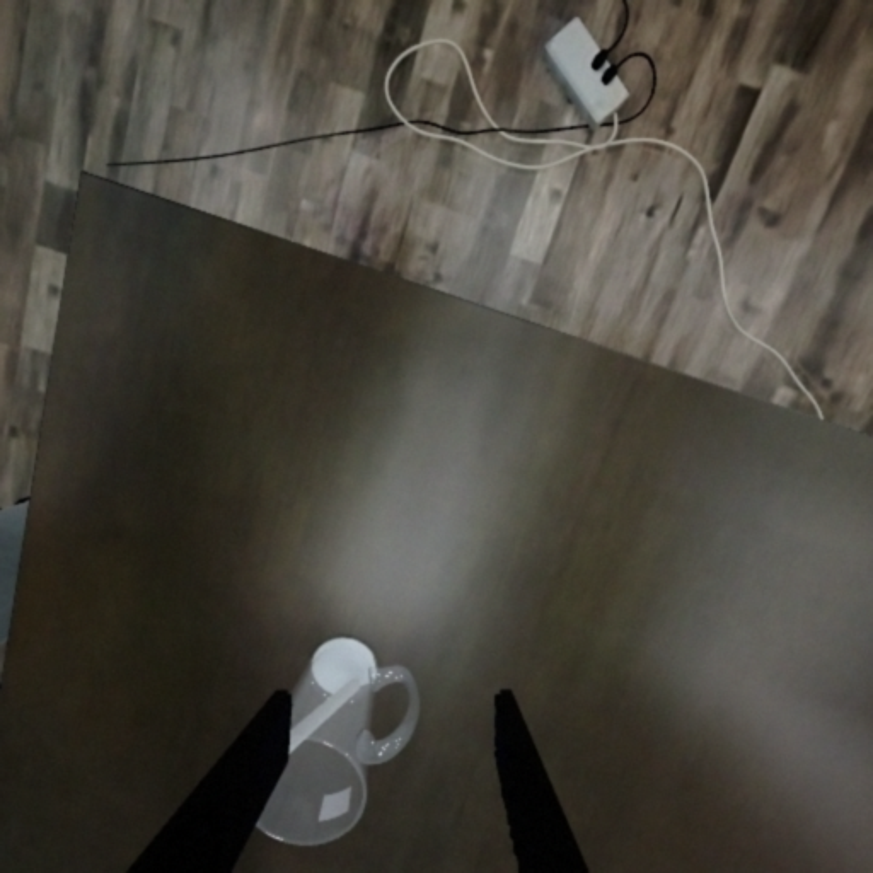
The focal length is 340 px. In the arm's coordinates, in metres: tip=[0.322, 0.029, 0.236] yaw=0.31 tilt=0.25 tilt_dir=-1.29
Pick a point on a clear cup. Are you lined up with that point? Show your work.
Clear cup: at (307, 792)
Spot straight below the gripper: (420, 523)
Error right in the image ≈ -0.080 m
Error up in the image ≈ -0.175 m
Image right, in the arm's axes = (cos(yaw), sin(yaw)) = (cos(0.31), sin(0.31)) = (0.952, 0.305)
Image up, in the arm's axes = (-sin(yaw), cos(yaw)) = (-0.305, 0.952)
Move = error right × image right + error up × image up = -0.080 × (0.952, 0.305) + (-0.175) × (-0.305, 0.952) = (-0.023, -0.191) m
Target = tip + move = (0.322, 0.029) + (-0.023, -0.191) = (0.299, -0.162) m
Length of the move = √((-0.023)² + (-0.191)²) = 0.192 m
Lined up (within 0.02 m)? 0.192 ≥ 0.02, so no
